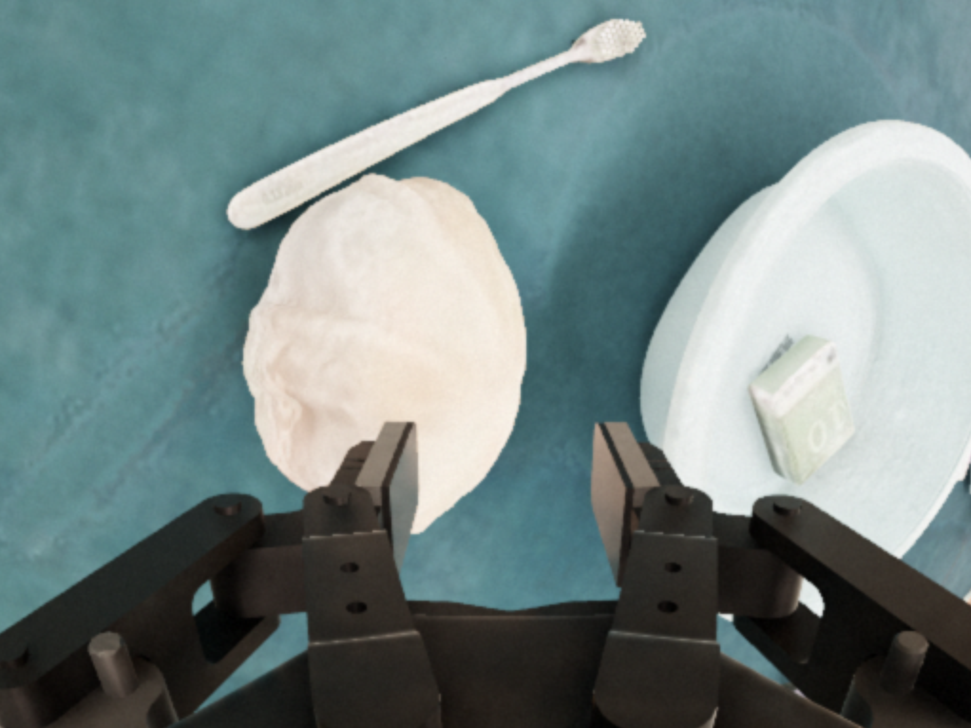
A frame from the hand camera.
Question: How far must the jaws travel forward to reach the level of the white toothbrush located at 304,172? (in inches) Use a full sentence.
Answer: The approach-axis offset between the TCP and the white toothbrush located at 304,172 is 4.1 inches.

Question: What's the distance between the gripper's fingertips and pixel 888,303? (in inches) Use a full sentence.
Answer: Measured from the fingertips, pixel 888,303 is 13.3 inches away.

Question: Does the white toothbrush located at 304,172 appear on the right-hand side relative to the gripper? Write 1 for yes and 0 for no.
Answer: 0

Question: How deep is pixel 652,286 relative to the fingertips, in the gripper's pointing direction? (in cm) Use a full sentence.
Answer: In the pointing direction, the distance still to close between the jaws and pixel 652,286 is 17.5 centimetres.

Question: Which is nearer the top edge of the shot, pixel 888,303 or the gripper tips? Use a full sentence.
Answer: Pixel 888,303 is closer to the top edge than the gripper tips.

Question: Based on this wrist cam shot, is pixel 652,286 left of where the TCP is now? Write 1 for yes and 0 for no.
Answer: 0

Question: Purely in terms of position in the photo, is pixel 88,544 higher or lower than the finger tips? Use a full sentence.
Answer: Pixel 88,544 is lower in the photo.

